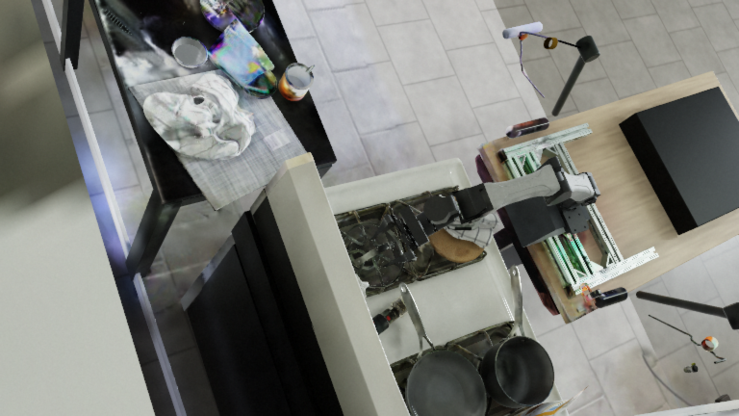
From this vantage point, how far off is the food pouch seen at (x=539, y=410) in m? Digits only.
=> 1.71
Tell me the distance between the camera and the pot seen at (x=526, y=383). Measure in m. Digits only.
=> 1.80
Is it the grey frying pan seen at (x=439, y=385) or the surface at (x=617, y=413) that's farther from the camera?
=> surface at (x=617, y=413)
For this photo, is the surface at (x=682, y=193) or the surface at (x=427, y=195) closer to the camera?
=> surface at (x=427, y=195)
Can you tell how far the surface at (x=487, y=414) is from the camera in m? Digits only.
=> 1.73
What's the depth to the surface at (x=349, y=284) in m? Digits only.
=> 1.45
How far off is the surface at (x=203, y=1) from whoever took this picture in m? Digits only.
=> 2.05
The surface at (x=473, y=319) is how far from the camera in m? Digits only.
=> 1.85
